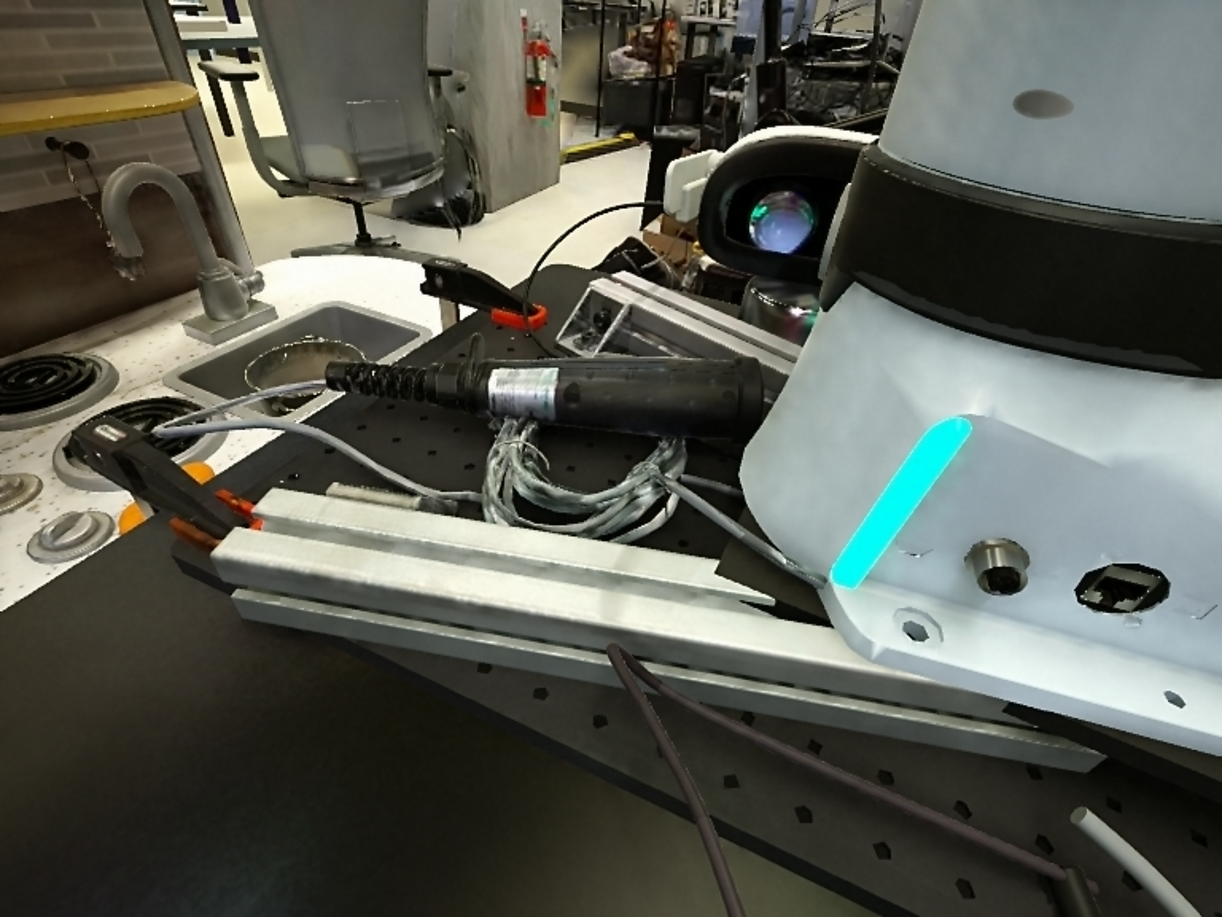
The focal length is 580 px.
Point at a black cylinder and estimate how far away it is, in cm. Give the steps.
Position in the image: (684, 392)
Edge pixels: (326, 367), (763, 402)
Apparent size = sqrt((763 - 326)**2 + (402 - 367)**2) = 438 px
Actual size ~ 24.8 cm
Distance from the camera = focal length * actual size / apparent size = 580 * 24.8 / 438 = 32.8 cm
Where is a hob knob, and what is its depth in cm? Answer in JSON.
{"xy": [75, 529], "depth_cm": 45.1}
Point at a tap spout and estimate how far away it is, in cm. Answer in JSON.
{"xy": [112, 204], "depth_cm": 56.6}
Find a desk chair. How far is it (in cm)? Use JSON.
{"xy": [361, 112], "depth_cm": 160.1}
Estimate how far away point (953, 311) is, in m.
0.165
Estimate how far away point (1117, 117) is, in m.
0.131
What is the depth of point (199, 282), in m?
0.683
